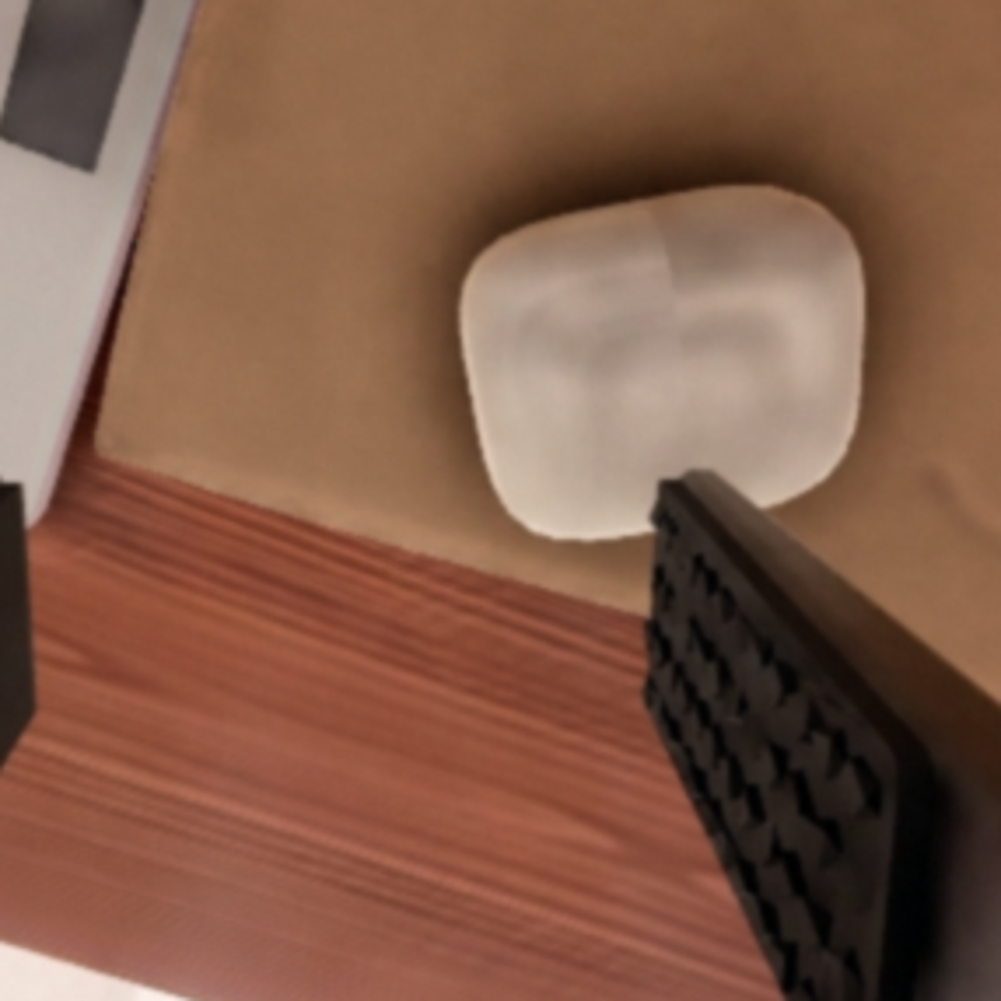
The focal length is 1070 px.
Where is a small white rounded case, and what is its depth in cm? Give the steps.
Position in the image: (572, 344)
Opposite edges: (472, 400), (863, 321)
Size in pixels = sqrt((863 - 472)**2 + (400 - 321)**2) = 399 px
True size ~ 4.8 cm
Distance = focal length * true size / size in pixels = 1070 * 4.8 / 399 = 12.9 cm
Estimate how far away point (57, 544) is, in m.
0.306
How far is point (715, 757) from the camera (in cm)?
8.4
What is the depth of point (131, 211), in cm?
24.4
